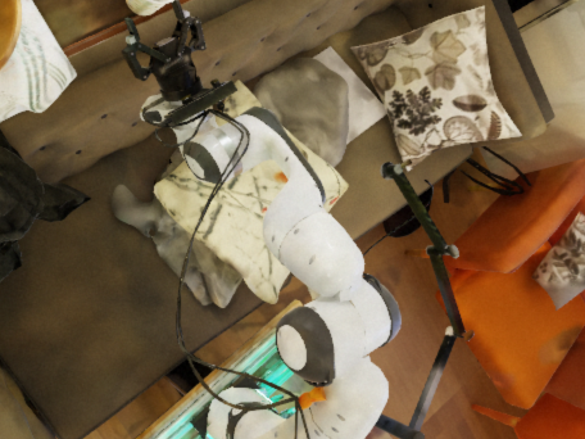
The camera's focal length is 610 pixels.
Taking depth into account, the floral pillow at 454,82 and the surface at 407,230 are 0.81m apart.
The range from the camera to the floral pillow at 454,82 is 1.87m.
Of the surface at 411,425 and the surface at 553,149, the camera is farther from the surface at 553,149.
From the surface at 326,389 to the surface at 411,425 it is 0.59m.
Measured from the camera, the surface at 76,114 is 1.36m away.
